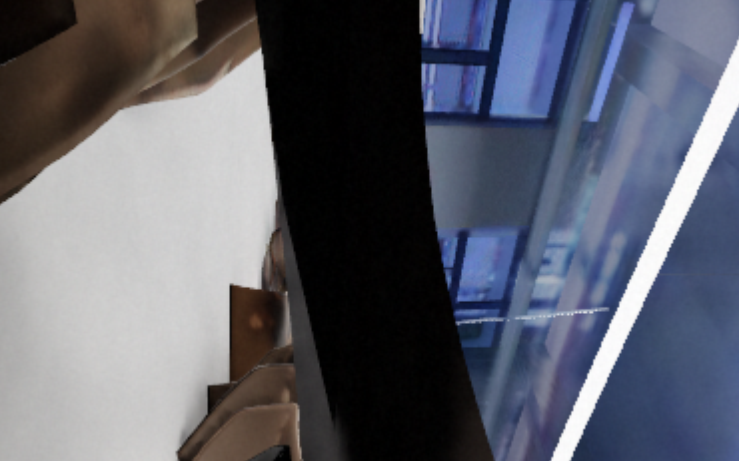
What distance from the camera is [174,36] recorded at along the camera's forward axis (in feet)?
1.07

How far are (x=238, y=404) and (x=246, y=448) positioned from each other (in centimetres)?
7.1

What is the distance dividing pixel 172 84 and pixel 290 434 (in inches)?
23.99

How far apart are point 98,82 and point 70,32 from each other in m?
0.03

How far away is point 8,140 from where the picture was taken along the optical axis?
22.7 centimetres

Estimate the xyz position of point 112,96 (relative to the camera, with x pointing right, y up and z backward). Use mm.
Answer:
(-135, 70, -293)

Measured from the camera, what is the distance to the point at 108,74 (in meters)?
0.29

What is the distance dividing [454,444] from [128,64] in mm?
326

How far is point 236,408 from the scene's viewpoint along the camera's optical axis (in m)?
0.87

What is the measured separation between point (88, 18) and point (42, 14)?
75mm

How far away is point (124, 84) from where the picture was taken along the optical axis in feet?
0.99

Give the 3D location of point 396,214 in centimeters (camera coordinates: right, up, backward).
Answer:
(0.1, 0.1, -2.5)

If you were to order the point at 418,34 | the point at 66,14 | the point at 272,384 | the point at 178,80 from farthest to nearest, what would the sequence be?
the point at 272,384, the point at 178,80, the point at 66,14, the point at 418,34

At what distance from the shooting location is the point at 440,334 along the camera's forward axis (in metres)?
0.02

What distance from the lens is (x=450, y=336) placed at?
1.8cm

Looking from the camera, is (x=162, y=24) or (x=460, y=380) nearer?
(x=460, y=380)

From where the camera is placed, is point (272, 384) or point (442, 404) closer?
point (442, 404)

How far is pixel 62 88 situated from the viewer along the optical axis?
0.26m

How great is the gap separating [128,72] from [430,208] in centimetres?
32.5

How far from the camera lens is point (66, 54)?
0.26m

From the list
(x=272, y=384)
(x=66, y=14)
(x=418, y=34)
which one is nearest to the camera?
(x=418, y=34)

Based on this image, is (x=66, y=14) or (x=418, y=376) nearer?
(x=418, y=376)

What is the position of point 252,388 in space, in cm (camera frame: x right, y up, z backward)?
(-19.2, -26.3, -89.4)
